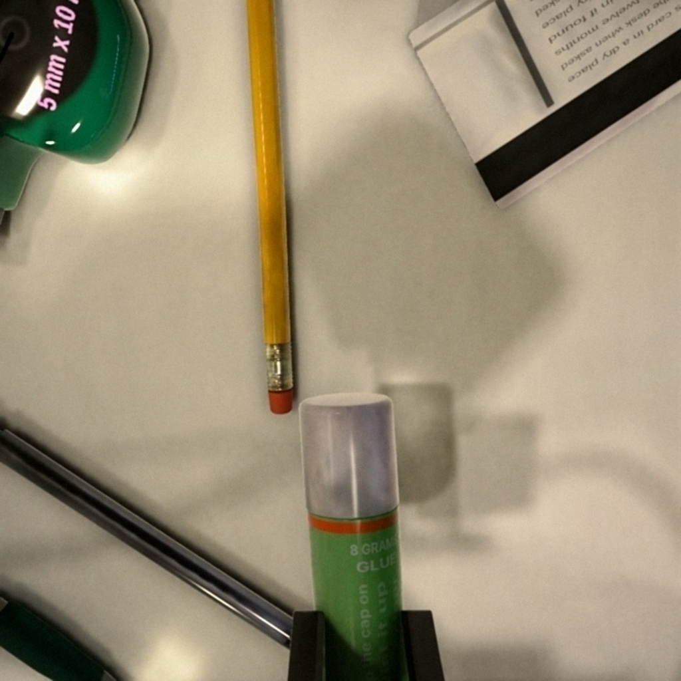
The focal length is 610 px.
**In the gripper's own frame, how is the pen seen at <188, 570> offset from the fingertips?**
5.0 centimetres to the left, 1.7 centimetres down and 4.3 centimetres forward

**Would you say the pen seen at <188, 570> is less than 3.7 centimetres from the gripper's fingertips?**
No

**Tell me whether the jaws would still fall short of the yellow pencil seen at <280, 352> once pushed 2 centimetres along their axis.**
Yes

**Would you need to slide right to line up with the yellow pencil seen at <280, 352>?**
No

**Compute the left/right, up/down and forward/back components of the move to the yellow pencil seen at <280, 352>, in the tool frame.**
2.2 centimetres to the left, 4.8 centimetres up and 5.6 centimetres forward

